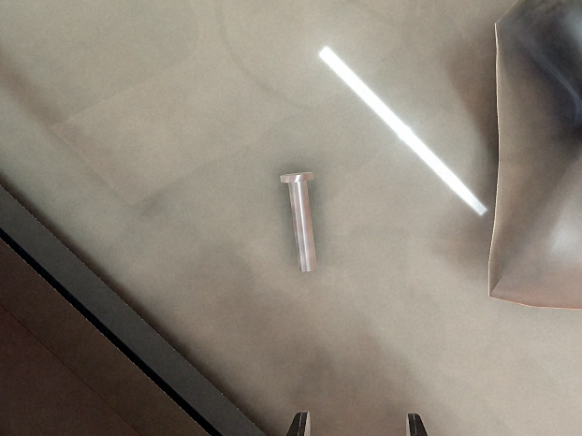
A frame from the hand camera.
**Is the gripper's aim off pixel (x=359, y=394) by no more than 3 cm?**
No.

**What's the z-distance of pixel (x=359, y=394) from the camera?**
Approx. 16.5 cm.

